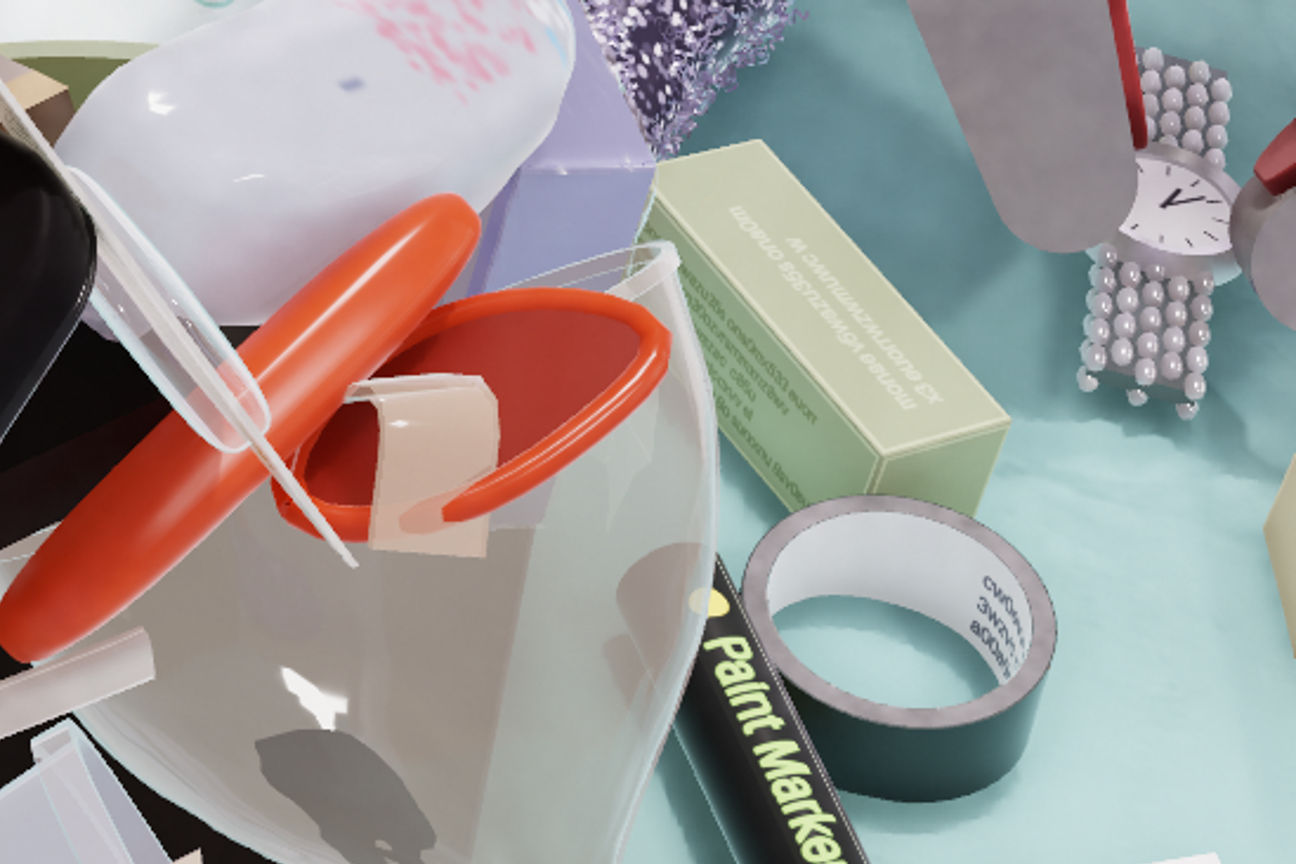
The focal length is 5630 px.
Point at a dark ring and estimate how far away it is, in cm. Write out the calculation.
Location: (926, 758)
Edges: (846, 495), (988, 785)
Size in pixels = sqrt((988 - 846)^2 + (785 - 495)^2) = 323 px
True size ≈ 4.1 cm
Depth = focal length * true size / size in pixels = 5630 * 4.1 / 323 = 71.5 cm
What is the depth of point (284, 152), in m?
0.573
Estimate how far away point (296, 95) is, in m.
0.580
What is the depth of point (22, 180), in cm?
49.6
